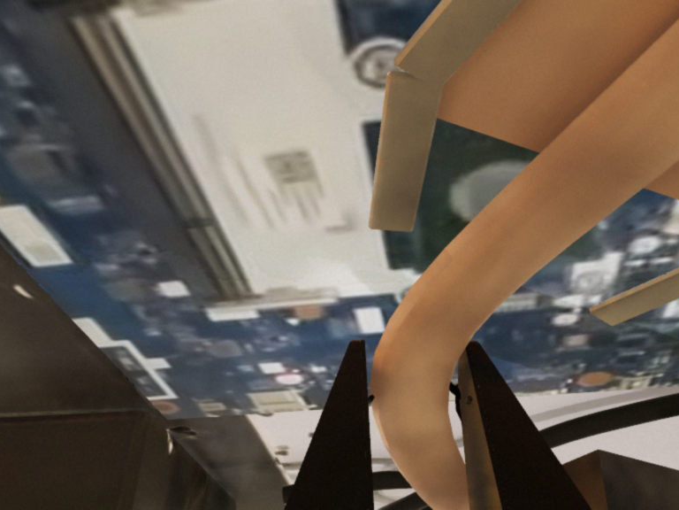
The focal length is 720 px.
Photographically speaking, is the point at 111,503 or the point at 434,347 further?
the point at 111,503

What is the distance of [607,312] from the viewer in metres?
0.064

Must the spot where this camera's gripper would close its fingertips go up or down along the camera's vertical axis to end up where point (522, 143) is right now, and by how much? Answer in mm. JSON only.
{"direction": "up", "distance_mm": 18}

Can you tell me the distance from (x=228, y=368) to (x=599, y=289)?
0.084m

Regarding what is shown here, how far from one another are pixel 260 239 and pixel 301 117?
0.030 m

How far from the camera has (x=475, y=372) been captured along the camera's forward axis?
72mm

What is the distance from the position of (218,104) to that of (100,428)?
14.9 centimetres

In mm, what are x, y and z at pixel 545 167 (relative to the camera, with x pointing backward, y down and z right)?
(-47, -6, 14)

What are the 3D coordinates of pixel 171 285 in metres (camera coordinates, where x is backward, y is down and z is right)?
(-0.138, 0.006, -0.032)

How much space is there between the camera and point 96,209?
0.392 feet

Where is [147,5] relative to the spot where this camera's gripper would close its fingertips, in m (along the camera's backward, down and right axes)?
(-0.005, -0.040, -0.032)

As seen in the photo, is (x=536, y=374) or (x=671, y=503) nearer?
(x=671, y=503)

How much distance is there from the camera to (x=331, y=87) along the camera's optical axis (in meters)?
0.097

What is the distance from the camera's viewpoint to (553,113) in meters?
0.046

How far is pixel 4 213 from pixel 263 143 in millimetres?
47

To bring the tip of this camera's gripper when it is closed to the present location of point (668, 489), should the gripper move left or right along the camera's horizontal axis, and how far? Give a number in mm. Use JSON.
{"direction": "right", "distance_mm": 39}

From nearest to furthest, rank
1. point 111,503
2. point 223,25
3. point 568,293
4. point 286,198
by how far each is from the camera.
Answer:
point 223,25, point 286,198, point 568,293, point 111,503

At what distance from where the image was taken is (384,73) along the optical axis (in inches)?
3.73

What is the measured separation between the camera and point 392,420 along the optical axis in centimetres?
7.9

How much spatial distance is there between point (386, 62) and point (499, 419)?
0.050m

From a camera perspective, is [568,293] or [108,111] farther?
[568,293]

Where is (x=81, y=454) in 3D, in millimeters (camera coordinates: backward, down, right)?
(-213, 58, -75)

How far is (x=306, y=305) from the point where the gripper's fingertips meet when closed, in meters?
0.064

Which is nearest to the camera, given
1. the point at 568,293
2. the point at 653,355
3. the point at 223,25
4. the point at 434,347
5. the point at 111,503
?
the point at 434,347

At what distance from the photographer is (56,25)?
9.0cm

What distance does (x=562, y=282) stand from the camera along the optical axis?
0.445 ft

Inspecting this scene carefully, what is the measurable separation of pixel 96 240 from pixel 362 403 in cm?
7.6
